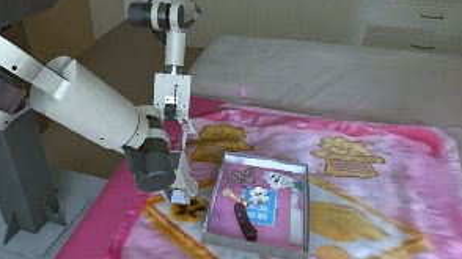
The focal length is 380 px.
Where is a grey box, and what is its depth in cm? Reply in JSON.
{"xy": [227, 156], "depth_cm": 111.0}
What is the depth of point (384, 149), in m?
1.178
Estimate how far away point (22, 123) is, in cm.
101.1
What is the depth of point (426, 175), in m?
1.078
